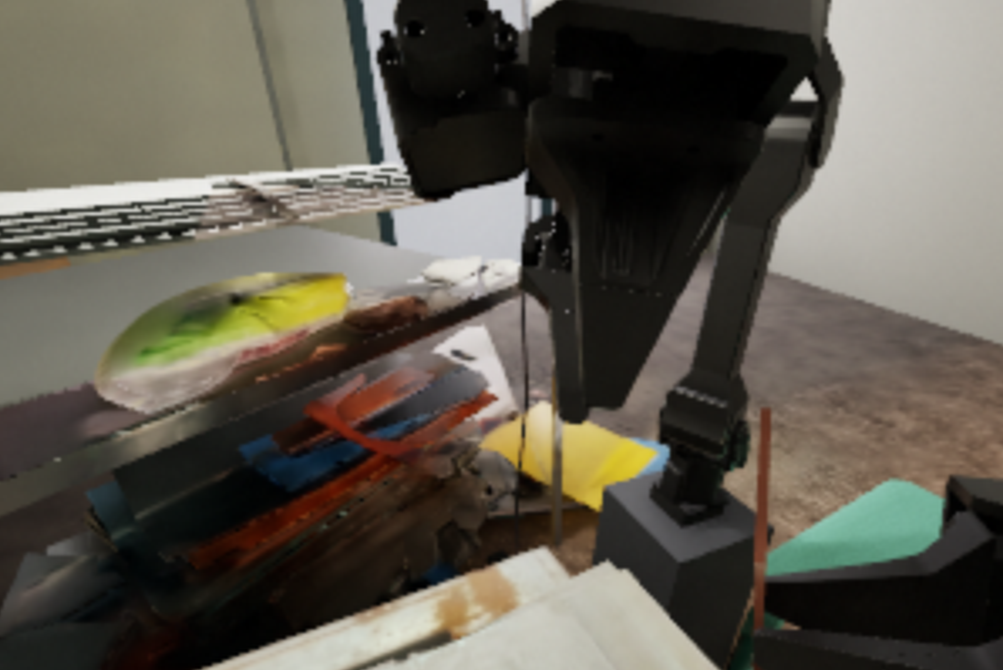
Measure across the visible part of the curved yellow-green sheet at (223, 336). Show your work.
Actual size ≈ 8.8 cm
Opposite edges: (198, 286), (238, 366)
Size in the image = √((238 − 198)² + (366 − 286)²) = 89 px
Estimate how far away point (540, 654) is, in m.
0.38
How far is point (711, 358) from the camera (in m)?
0.49
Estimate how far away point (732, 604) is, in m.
0.63
